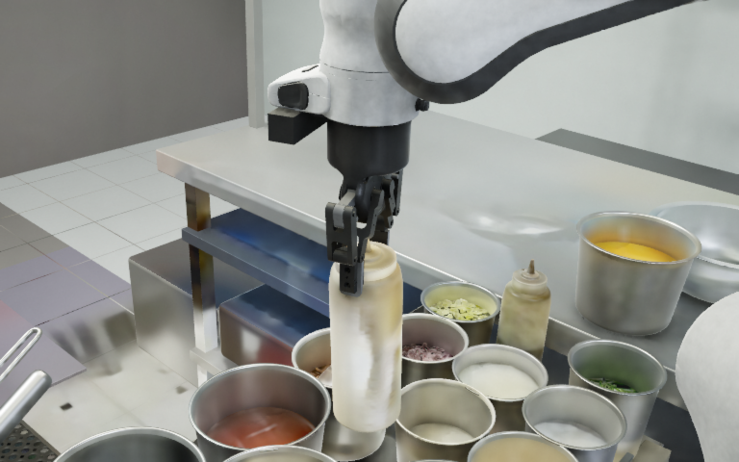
Need depth of the metal utensil at (14,414) from the camera.
roughly 0.82 m
Need depth of pixel (588,317) from the camera.
roughly 1.10 m
Need depth of pixel (73,434) from the camera.
roughly 2.09 m
Need depth of pixel (497,142) from the camera.
roughly 1.83 m
Need depth of pixel (397,440) from the camera.
roughly 0.90 m
Need depth of pixel (89,340) from the camera.
roughly 2.50 m
Looking at this photo, what's the depth of pixel (156,279)?
roughly 2.24 m
I'm checking: pixel (165,171) further than 3.5 m from the camera? (yes/no)
no
